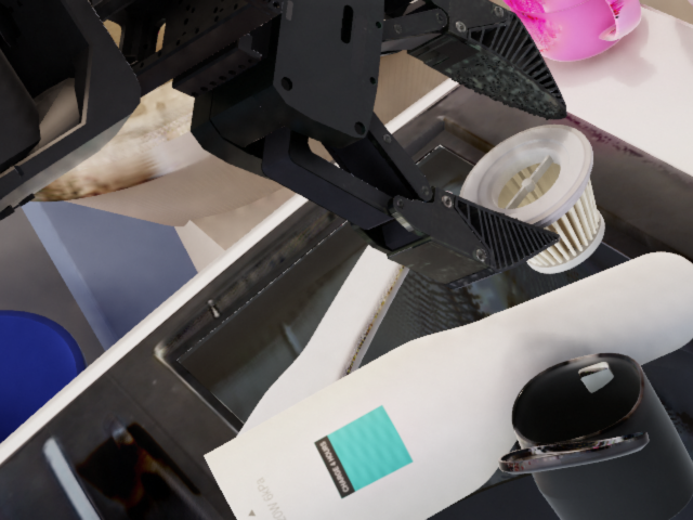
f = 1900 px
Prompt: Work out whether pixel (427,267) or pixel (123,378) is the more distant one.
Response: pixel (123,378)

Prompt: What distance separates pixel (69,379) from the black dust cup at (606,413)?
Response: about 124.5cm

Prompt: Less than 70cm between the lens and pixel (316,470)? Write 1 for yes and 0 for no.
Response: 0

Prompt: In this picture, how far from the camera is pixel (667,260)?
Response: about 91.1cm

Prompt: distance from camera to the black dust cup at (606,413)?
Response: about 85.3cm

